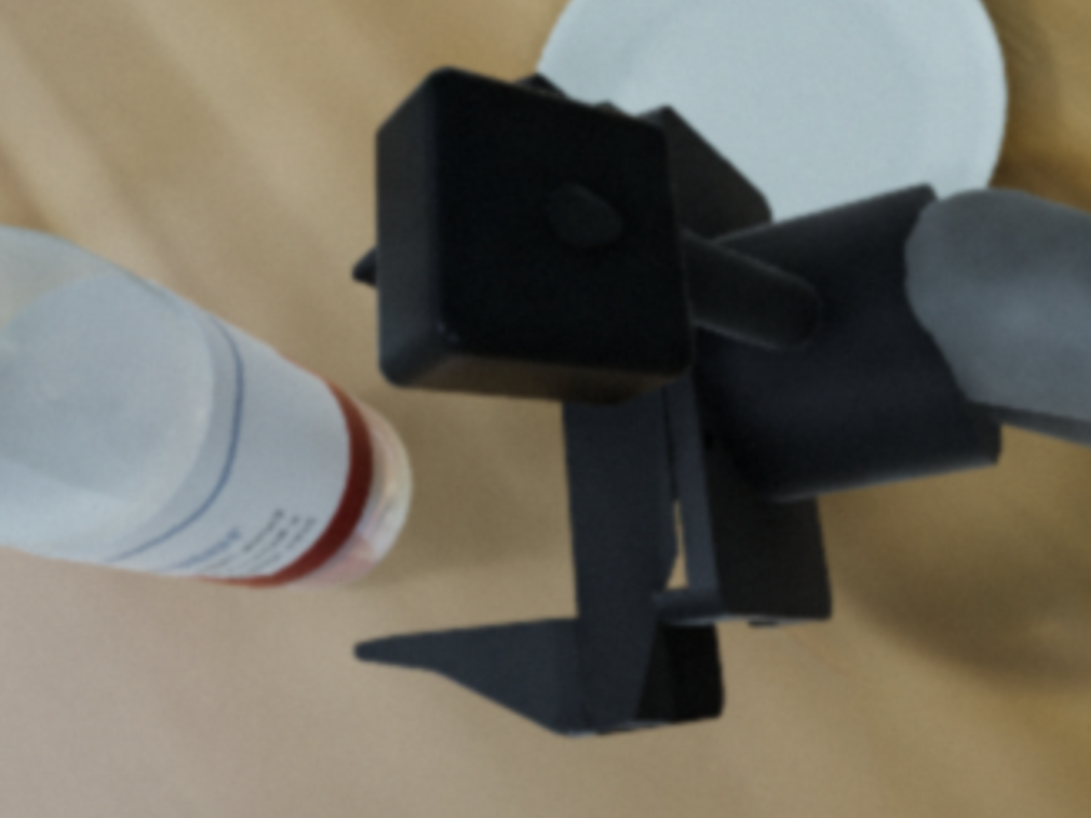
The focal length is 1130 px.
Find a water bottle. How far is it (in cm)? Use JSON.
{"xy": [124, 417], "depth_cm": 21.4}
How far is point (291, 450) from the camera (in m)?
0.273
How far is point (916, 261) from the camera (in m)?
0.200
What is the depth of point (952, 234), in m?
0.197
